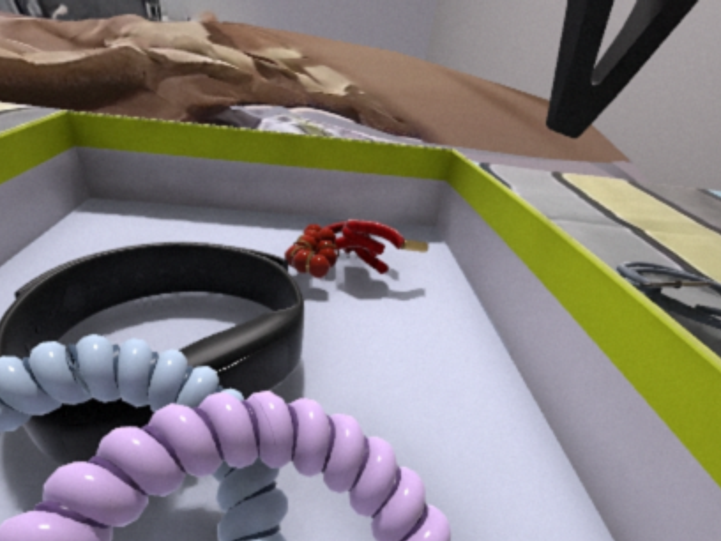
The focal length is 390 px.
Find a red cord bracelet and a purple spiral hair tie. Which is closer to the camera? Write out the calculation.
Red cord bracelet: at (357, 239), depth ≈ 12.0 cm
Purple spiral hair tie: at (80, 501), depth ≈ 3.7 cm
Depths: 3.7 < 12.0
Closer to the camera: purple spiral hair tie
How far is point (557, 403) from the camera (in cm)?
8.7
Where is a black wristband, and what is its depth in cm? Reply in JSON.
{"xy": [25, 320], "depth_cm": 7.8}
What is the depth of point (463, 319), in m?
0.12
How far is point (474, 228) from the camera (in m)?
0.14
